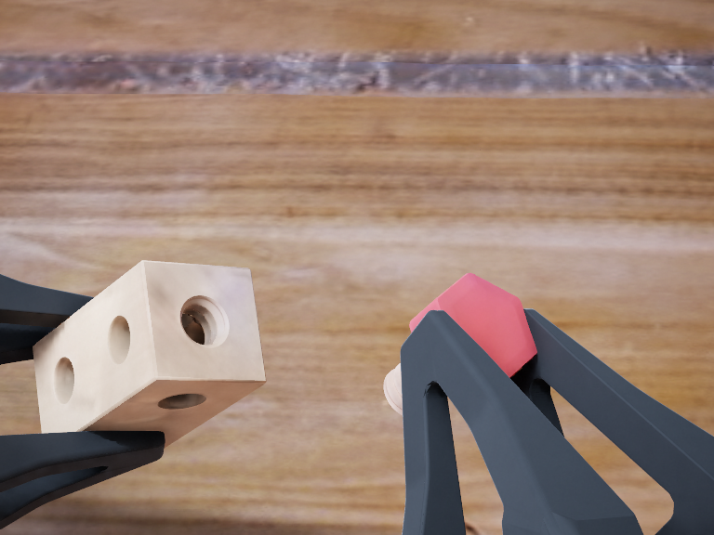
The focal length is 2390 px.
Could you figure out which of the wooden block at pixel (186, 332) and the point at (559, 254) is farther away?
the point at (559, 254)

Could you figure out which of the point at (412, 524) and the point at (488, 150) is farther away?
the point at (488, 150)

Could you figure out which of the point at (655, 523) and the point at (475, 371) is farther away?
the point at (655, 523)

